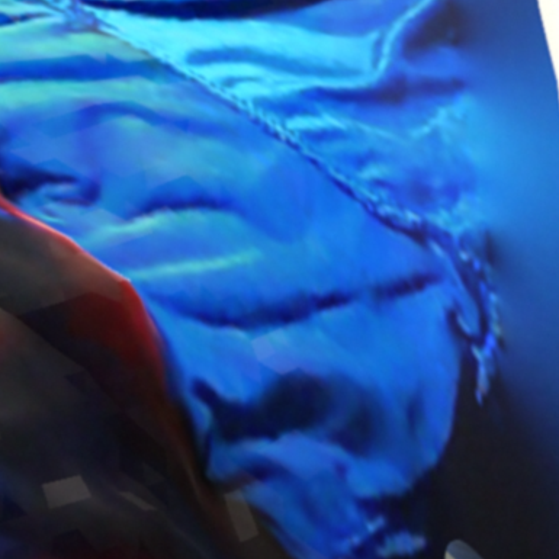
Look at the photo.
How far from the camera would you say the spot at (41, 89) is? ~21 centimetres.
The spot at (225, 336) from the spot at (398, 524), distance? ~4 centimetres.
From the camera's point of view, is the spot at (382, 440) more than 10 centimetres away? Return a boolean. True
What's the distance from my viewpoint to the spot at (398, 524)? ~23 centimetres.
